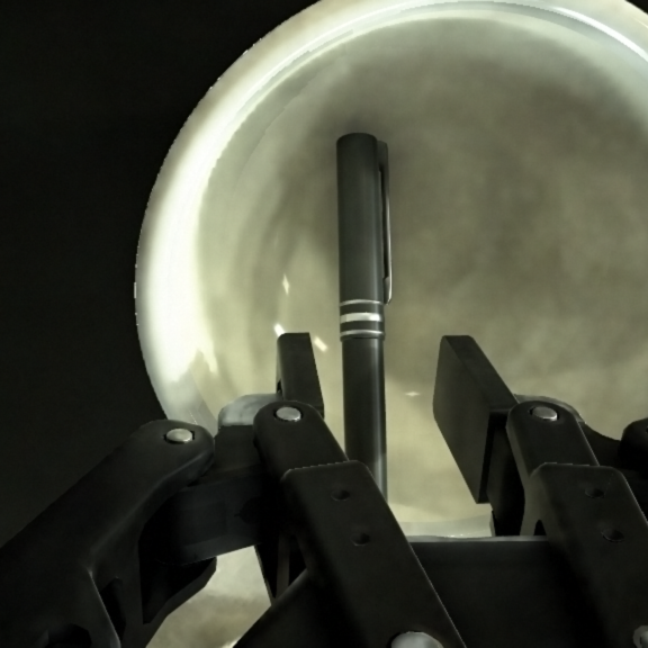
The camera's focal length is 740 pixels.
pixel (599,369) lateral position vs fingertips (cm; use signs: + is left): -6.3
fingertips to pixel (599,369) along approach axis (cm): 1.4
